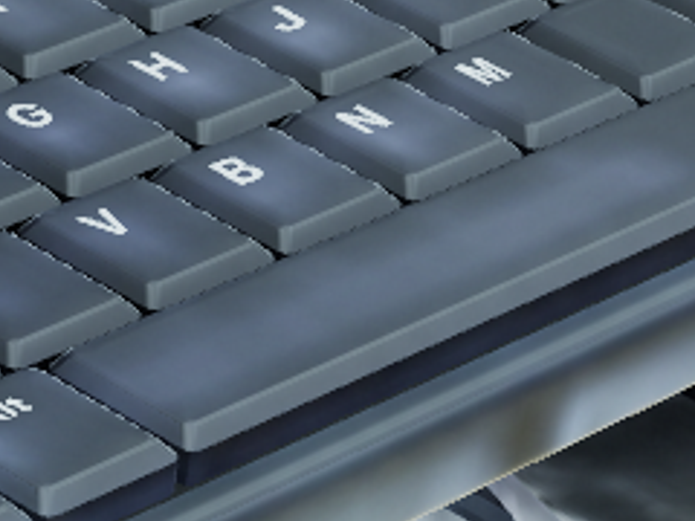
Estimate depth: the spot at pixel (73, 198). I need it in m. 0.551 metres
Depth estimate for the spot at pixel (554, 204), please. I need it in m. 0.563 metres
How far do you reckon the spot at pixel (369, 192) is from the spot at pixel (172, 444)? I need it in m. 0.053 metres
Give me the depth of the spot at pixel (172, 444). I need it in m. 0.514 metres
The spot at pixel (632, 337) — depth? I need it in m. 0.556 metres
